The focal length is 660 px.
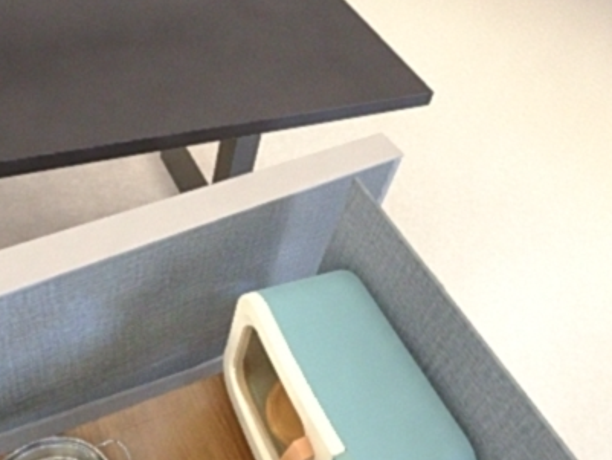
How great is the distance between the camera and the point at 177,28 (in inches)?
39.33

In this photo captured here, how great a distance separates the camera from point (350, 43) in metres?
1.090

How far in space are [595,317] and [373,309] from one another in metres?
1.467

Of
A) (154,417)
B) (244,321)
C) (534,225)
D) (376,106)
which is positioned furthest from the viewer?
(534,225)

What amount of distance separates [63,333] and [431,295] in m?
0.319

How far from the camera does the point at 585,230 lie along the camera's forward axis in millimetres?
2086

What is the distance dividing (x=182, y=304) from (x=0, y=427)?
0.638 ft

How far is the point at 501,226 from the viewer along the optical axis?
78.74 inches

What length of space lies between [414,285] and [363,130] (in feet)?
5.484

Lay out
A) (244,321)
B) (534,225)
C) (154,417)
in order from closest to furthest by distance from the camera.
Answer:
(244,321)
(154,417)
(534,225)

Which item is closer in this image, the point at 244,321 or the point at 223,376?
the point at 244,321

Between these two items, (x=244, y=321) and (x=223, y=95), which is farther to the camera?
(x=223, y=95)

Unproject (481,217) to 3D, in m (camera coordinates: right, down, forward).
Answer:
(0.540, -0.040, 2.007)

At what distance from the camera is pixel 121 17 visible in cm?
98.3

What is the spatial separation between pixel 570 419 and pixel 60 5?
140.1cm

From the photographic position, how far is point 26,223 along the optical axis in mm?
1605

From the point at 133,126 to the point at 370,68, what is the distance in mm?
410

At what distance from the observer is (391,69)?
1.065m

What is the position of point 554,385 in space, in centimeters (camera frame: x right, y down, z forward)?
(61.9, 38.3, 163.9)

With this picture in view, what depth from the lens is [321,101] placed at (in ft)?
3.142

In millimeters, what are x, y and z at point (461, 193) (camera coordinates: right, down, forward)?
(493, -118, 2065)

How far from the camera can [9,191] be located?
165.8cm
